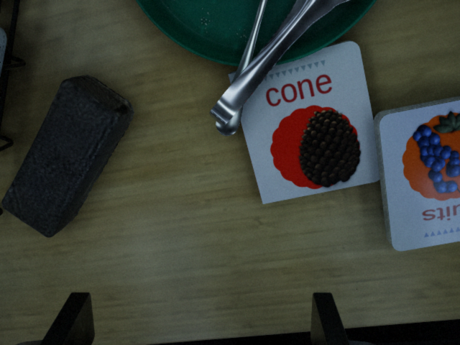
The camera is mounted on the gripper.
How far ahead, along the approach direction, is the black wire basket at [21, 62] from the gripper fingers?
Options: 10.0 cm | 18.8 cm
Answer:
18.8 cm
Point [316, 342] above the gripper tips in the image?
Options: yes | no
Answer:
no
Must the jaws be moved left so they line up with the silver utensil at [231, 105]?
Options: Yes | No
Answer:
No
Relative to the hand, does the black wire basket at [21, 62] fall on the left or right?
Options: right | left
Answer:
left
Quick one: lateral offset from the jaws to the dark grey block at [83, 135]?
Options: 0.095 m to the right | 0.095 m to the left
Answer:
0.095 m to the left
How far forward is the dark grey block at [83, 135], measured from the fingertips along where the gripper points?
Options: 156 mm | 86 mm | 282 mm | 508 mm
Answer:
156 mm
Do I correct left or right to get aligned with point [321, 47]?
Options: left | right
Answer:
right
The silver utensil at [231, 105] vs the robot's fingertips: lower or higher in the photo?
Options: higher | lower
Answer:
higher
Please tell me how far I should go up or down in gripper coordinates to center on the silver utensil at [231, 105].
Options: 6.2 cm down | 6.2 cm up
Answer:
6.2 cm up
